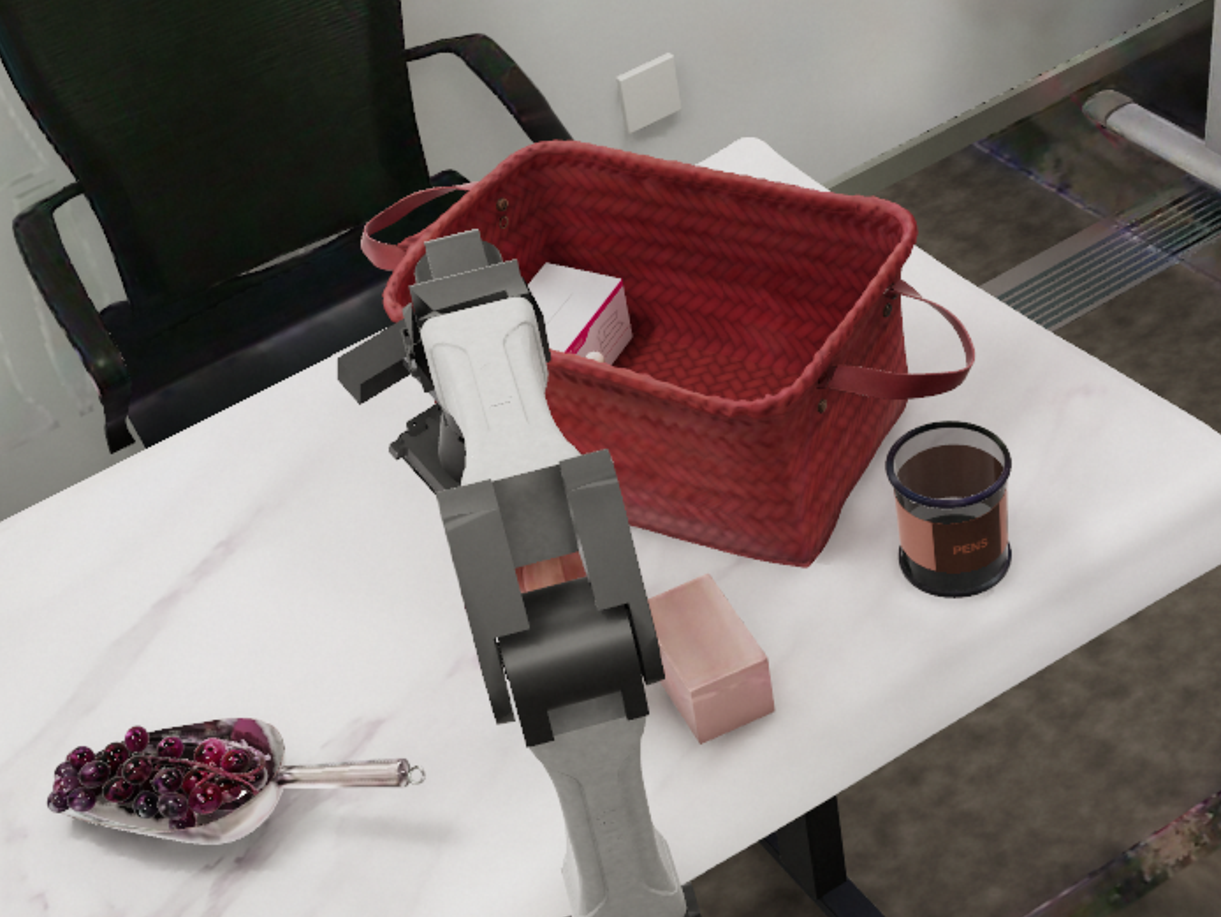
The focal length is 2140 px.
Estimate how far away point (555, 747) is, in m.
1.113
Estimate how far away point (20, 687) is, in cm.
166.1
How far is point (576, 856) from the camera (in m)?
1.190
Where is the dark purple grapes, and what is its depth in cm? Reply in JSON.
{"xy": [92, 771], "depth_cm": 151.1}
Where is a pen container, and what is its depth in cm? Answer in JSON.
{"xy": [957, 518], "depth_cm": 154.0}
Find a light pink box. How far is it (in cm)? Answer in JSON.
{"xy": [731, 697], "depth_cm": 150.8}
